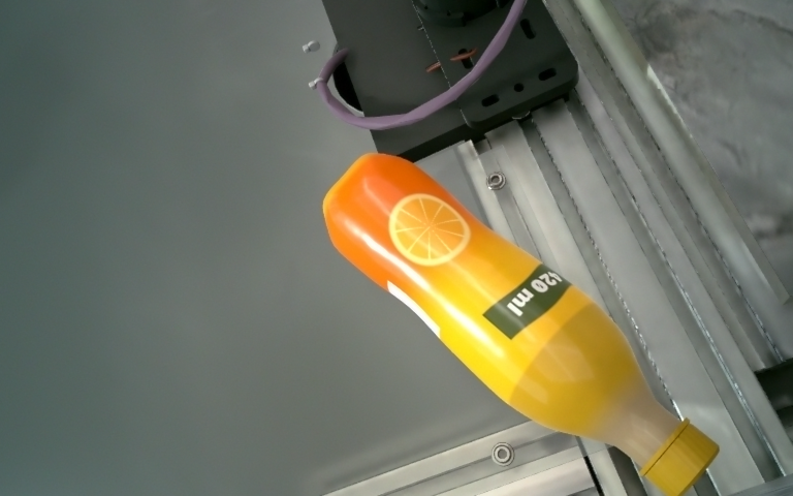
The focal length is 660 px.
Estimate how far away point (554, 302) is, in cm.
29.9
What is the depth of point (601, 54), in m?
0.43
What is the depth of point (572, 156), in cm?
38.9
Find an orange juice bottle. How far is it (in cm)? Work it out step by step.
Location: (552, 334)
Opposite edges: (343, 175), (660, 446)
Size in pixels = √((660 − 343)² + (446 − 175)²) = 417 px
Actual size ≈ 19.7 cm
Distance from the camera = focal length × actual size ÷ size in pixels = 660 × 19.7 ÷ 417 = 31.2 cm
